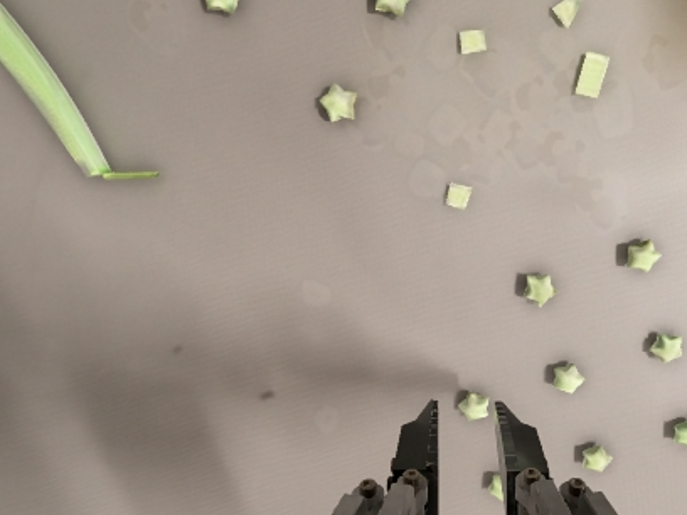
Depth reading at point (167,303)?
[A] 137 millimeters [B] 244 millimeters [C] 43 millimeters [D] 77 millimeters
B
Depth reading at point (344,116)?
[A] 363 millimeters [B] 98 millimeters [C] 189 millimeters
C
Depth reading at point (485,145)?
[A] 284 millimeters [B] 181 millimeters [C] 74 millimeters [D] 116 millimeters
B
Depth reading at point (546,330)?
[A] 431 millimeters [B] 196 millimeters
B
Depth reading at point (303,453)?
[A] 249 millimeters [B] 140 millimeters
A
Depth reading at point (106,470)?
[A] 95 millimeters [B] 55 millimeters [C] 282 millimeters [D] 163 millimeters
C
Say the depth of point (303,303).
[A] 225 millimeters [B] 64 millimeters [C] 120 millimeters
A
